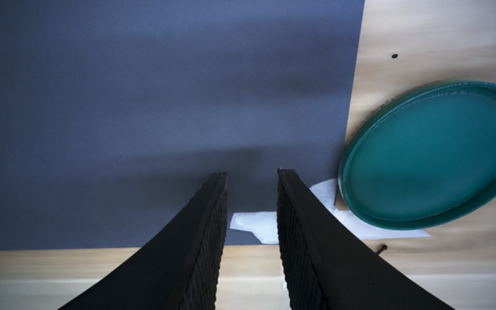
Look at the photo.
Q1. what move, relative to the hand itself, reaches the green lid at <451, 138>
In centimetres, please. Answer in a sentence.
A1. For the tool tip to get to the green lid, move it 9.5 cm to the right, 1.1 cm up and 2.8 cm forward.

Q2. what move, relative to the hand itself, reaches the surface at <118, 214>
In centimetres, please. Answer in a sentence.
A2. For the tool tip to get to the surface at <118, 214>, move it 8.9 cm to the left, 5.1 cm down and 3.7 cm forward.

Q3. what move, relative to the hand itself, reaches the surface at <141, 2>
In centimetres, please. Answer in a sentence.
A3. For the tool tip to get to the surface at <141, 2>, move it 4.4 cm to the left, 6.5 cm up and 3.2 cm forward.

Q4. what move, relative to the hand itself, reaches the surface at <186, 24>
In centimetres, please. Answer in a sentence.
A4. For the tool tip to get to the surface at <186, 24>, move it 2.7 cm to the left, 5.8 cm up and 3.2 cm forward.

